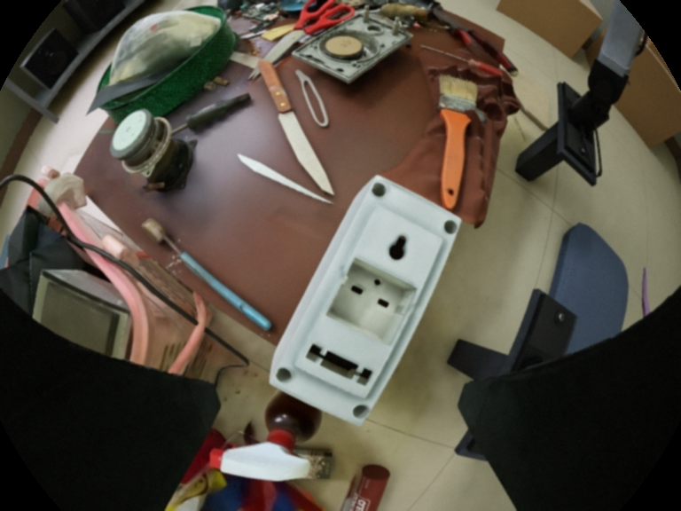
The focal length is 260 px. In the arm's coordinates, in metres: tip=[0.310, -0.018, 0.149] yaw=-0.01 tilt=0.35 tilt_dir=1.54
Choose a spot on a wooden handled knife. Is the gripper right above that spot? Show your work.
Wooden handled knife: pixel (274, 82)
Where the gripper would land: (338, 345)
Gap right in the image ≈ -0.087 m
Gap up in the image ≈ 0.304 m
Image right, in the arm's axes = (cos(yaw), sin(yaw)) = (cos(-0.01), sin(-0.01)) = (1.000, -0.010)
Image up, in the arm's axes = (-sin(yaw), cos(yaw)) = (0.010, 1.000)
Move = gap right × image right + gap up × image up = -0.087 × (1.000, -0.010) + 0.304 × (0.010, 1.000) = (-0.084, 0.305) m
Goal = tip + move = (0.310, -0.018) + (-0.084, 0.305) = (0.226, 0.287) m
Distance to move = √((-0.084)² + 0.305²) = 0.316 m
Lined up (within 0.02 m)? 0.316 ≥ 0.02, so no
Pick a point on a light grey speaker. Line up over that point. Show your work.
Light grey speaker: pixel (366, 262)
Where the gripper would land: (338, 345)
Gap right in the image ≈ 0.017 m
Gap up in the image ≈ 0.049 m
Image right, in the arm's axes = (cos(yaw), sin(yaw)) = (cos(-0.01), sin(-0.01)) = (1.000, -0.010)
Image up, in the arm's axes = (-sin(yaw), cos(yaw)) = (0.010, 1.000)
Move = gap right × image right + gap up × image up = 0.017 × (1.000, -0.010) + 0.049 × (0.010, 1.000) = (0.017, 0.049) m
Goal = tip + move = (0.310, -0.018) + (0.017, 0.049) = (0.327, 0.031) m
Distance to move = √(0.017² + 0.049²) = 0.052 m
Lined up before the move (within 0.02 m)? 0.052 ≥ 0.02, so no
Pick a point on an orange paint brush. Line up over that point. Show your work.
Orange paint brush: pixel (460, 95)
Where the gripper would land: (338, 345)
Gap right in the image ≈ 0.166 m
Gap up in the image ≈ 0.289 m
Image right, in the arm's axes = (cos(yaw), sin(yaw)) = (cos(-0.01), sin(-0.01)) = (1.000, -0.010)
Image up, in the arm's axes = (-sin(yaw), cos(yaw)) = (0.010, 1.000)
Move = gap right × image right + gap up × image up = 0.166 × (1.000, -0.010) + 0.289 × (0.010, 1.000) = (0.169, 0.287) m
Goal = tip + move = (0.310, -0.018) + (0.169, 0.287) = (0.479, 0.269) m
Distance to move = √(0.169² + 0.287²) = 0.333 m
Lined up before the move (within 0.02 m)? 0.333 ≥ 0.02, so no
